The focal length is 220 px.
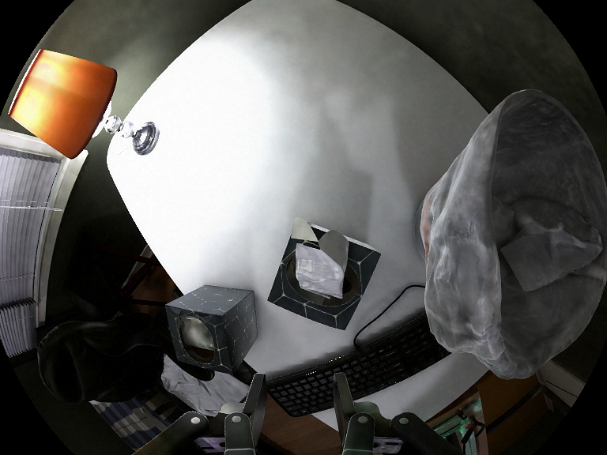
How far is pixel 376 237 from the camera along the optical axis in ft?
1.26

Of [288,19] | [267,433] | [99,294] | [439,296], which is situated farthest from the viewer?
[267,433]

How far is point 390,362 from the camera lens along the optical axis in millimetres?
361

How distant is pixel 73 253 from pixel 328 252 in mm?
1174

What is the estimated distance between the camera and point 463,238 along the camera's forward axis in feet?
0.42

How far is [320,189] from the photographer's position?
1.297 ft

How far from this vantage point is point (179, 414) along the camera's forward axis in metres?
0.89

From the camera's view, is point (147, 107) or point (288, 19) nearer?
point (288, 19)

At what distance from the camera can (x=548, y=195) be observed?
0.18 m

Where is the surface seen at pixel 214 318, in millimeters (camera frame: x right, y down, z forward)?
(-129, 132, 286)

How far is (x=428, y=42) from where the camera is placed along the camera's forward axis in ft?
1.09

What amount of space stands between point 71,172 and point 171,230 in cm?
48.0

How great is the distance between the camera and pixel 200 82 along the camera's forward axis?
0.43 m

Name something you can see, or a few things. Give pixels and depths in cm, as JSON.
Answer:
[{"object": "table lamp", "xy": [88, 98], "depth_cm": 19.1}, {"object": "dark tissue box", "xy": [211, 333], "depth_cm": 28.7}, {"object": "used tissues", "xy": [524, 247], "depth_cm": 17.5}]

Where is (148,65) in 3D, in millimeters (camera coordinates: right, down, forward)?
(-454, -475, 414)

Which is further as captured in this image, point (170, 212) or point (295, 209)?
point (170, 212)

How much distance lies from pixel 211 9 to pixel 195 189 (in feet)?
1.88

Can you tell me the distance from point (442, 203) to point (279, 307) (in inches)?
13.23
